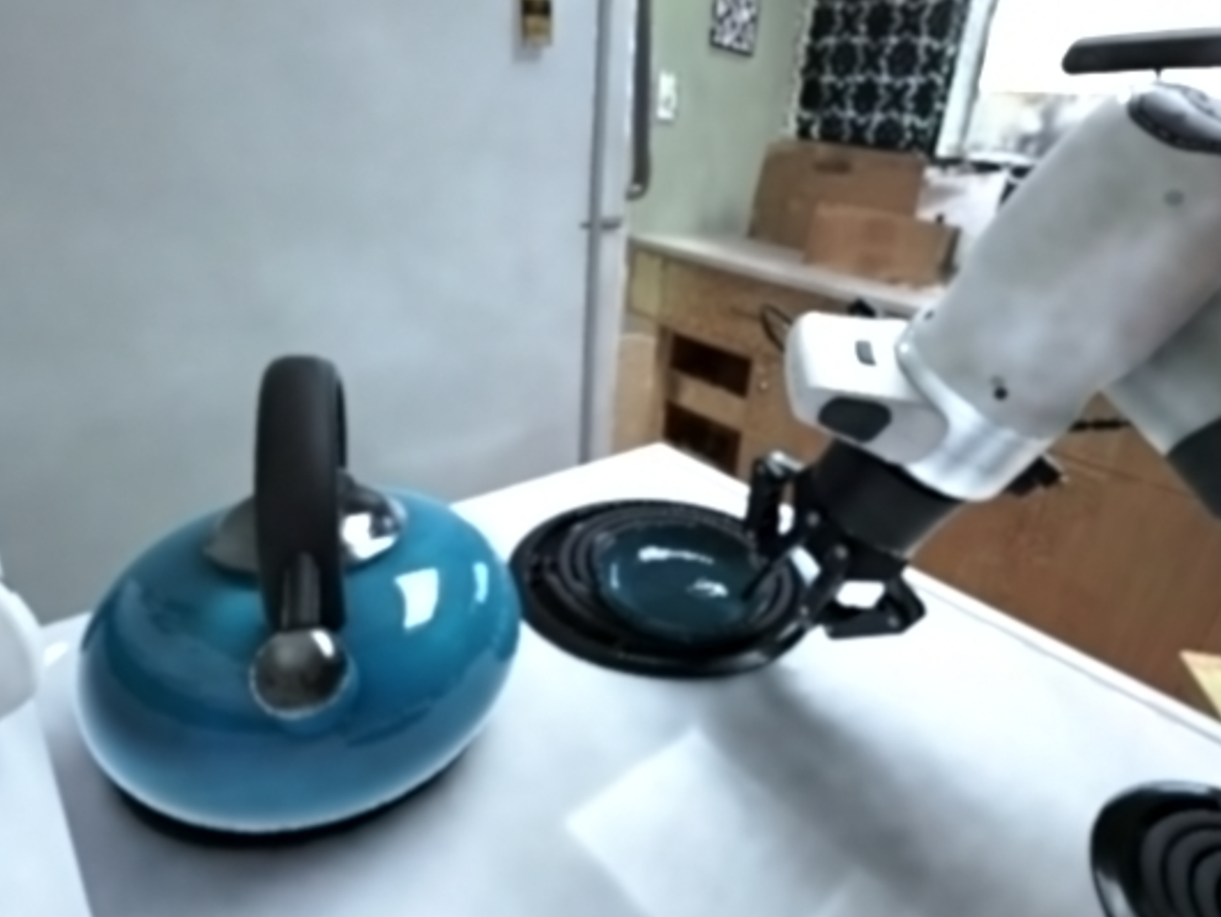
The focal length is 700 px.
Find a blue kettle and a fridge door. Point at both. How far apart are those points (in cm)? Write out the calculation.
Blue kettle: at (323, 667), depth: about 24.9 cm
Fridge door: at (609, 358), depth: about 99.4 cm
Offset in the image plane: about 20.7 cm
Depth offset = 99.4 - 24.9 = 74.5 cm
Total distance = sqrt(offset in the image plane^2 + depth offset^2) = sqrt(20.7^2 + 74.5^2) = 77.3 cm
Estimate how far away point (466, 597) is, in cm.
34.0
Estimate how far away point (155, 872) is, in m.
0.307
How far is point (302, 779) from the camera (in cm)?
28.5
